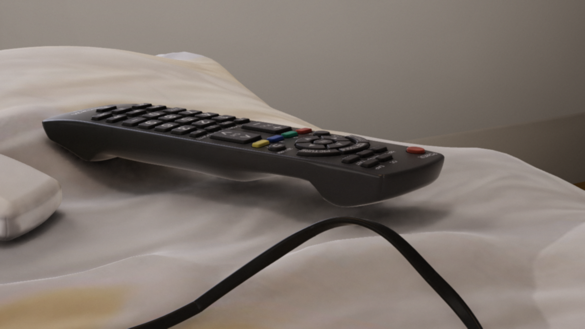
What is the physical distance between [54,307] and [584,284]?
201mm

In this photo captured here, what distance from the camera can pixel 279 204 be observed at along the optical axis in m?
0.72

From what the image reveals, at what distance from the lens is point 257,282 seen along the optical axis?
1.993 feet

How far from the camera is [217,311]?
0.59 m

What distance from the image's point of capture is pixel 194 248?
669 millimetres

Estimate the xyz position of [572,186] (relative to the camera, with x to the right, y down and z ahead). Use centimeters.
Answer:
(13.4, 1.0, 76.4)

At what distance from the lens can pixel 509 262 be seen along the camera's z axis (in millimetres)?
624

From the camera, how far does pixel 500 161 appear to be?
779 millimetres

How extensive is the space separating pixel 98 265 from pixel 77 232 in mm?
43

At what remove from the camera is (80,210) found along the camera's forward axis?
732 millimetres

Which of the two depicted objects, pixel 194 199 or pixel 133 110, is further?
pixel 133 110

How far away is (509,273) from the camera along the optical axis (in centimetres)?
61.5

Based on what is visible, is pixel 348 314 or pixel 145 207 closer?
pixel 348 314

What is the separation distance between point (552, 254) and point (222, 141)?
0.557 ft

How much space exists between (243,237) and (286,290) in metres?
0.09

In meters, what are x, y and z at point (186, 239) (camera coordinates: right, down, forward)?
(-0.045, 0.032, 0.687)

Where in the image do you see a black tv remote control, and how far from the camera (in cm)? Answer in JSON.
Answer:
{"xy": [170, 139], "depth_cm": 73.9}

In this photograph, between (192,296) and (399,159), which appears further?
(399,159)
